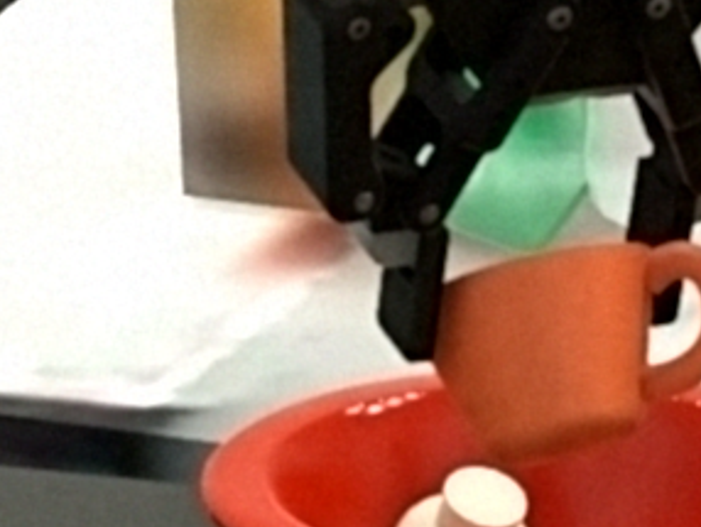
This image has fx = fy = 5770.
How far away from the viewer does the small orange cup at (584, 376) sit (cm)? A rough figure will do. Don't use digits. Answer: one hundred thirty-six centimetres
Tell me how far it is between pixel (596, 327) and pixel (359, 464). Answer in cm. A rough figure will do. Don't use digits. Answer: twenty-one centimetres
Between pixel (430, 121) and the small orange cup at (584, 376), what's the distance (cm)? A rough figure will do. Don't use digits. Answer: seven centimetres
